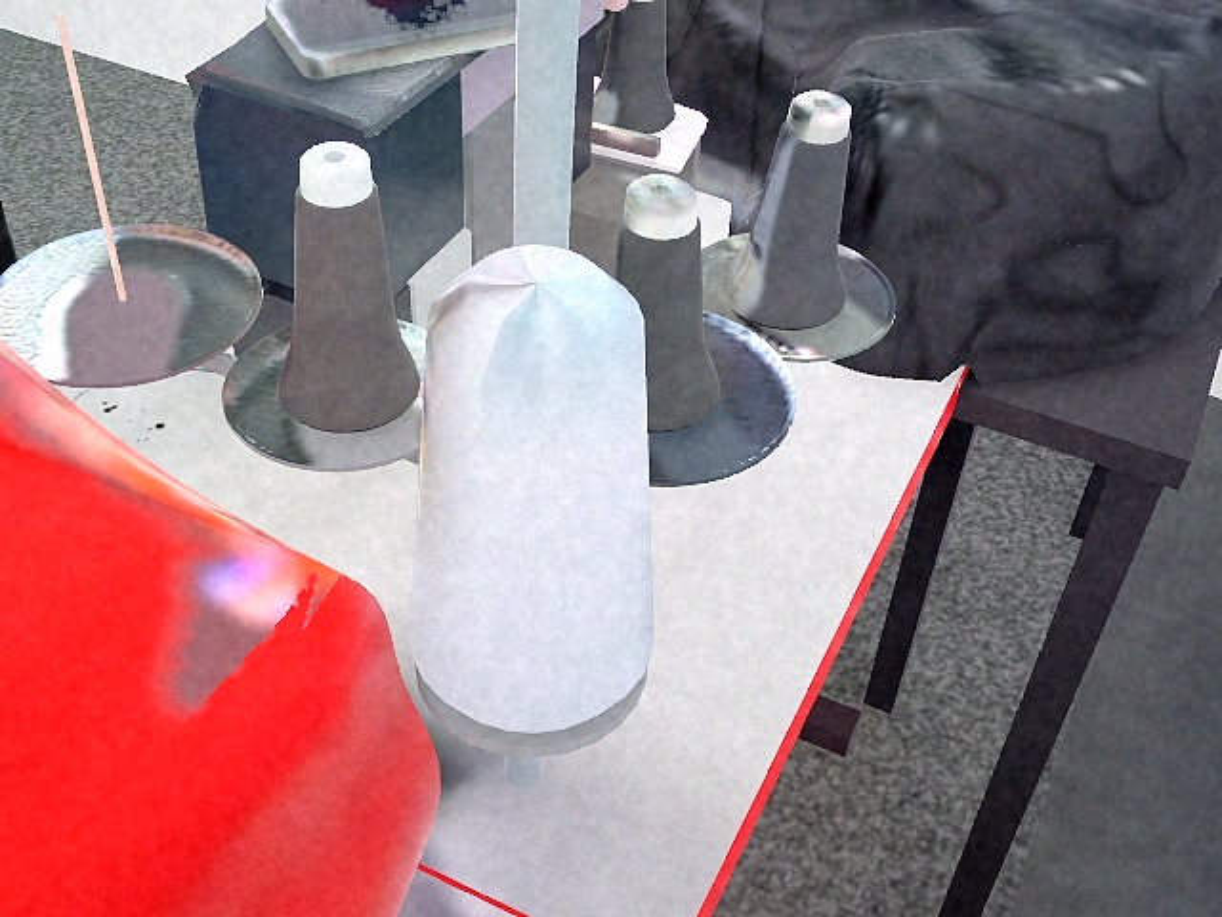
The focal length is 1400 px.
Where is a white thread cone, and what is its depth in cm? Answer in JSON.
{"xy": [537, 614], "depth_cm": 46.0}
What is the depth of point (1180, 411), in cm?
97.6
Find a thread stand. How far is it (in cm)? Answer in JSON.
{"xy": [149, 293], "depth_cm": 67.0}
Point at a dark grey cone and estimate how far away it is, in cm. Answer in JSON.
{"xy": [340, 222], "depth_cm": 55.2}
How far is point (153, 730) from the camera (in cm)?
39.9
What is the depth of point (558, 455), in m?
0.423
